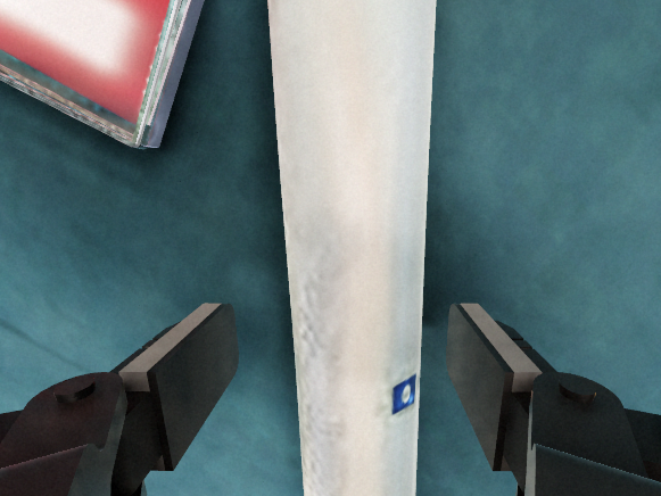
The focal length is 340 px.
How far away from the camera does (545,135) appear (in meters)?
0.097

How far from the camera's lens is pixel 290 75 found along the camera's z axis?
2.84 inches

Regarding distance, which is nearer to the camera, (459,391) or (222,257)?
(459,391)

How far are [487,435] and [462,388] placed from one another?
0.017 m

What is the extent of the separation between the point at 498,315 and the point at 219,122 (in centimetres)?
10.9

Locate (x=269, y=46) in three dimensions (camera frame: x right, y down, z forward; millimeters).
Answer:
(-16, -57, 102)

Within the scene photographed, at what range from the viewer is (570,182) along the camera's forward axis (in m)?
0.099

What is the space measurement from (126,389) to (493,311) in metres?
0.104

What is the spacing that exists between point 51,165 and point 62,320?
5.4 cm

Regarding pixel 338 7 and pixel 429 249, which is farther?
pixel 429 249

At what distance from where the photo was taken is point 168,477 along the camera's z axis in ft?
0.465

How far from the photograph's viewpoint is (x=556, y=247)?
103mm

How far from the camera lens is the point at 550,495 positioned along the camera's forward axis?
28mm

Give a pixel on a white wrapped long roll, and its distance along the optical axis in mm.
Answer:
(364, 362), 81 mm

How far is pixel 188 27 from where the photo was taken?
0.100 m

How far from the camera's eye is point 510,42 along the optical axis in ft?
0.308

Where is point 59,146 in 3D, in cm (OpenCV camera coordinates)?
(-8.3, -3.1, 11.7)

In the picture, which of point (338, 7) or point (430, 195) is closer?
point (338, 7)
